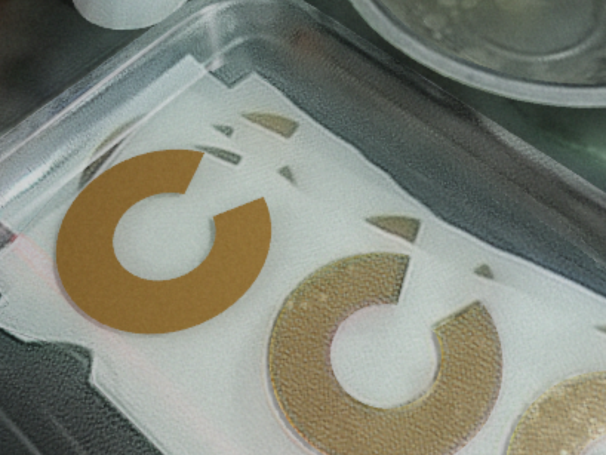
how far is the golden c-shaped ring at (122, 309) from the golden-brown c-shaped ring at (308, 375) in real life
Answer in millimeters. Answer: Around 76mm.
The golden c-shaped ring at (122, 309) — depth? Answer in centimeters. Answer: The depth is 29.4cm.
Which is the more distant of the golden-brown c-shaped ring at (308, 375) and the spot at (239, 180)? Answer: The spot at (239, 180) is deeper.
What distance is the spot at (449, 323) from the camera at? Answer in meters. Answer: Depth: 0.284m.
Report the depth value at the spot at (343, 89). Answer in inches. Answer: 13.6in.
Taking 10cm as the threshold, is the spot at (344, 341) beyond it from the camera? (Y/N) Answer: Y
